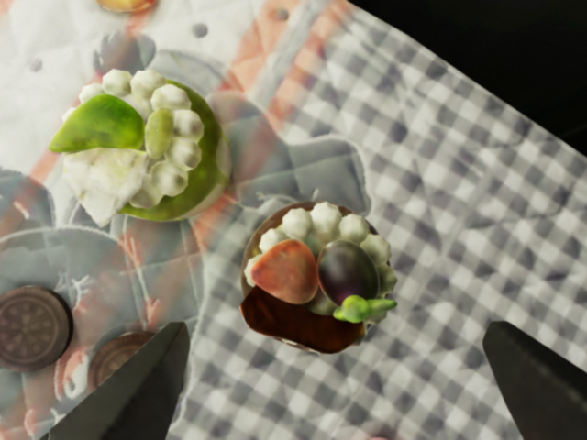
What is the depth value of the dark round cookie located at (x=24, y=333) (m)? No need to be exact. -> ~0.16m
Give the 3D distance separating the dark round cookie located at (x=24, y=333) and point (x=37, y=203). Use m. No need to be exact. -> ~0.07m
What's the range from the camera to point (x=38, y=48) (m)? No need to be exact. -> ~0.18m
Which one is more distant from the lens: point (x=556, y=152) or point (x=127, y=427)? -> point (x=556, y=152)
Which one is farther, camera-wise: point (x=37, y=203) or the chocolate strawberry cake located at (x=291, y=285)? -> point (x=37, y=203)
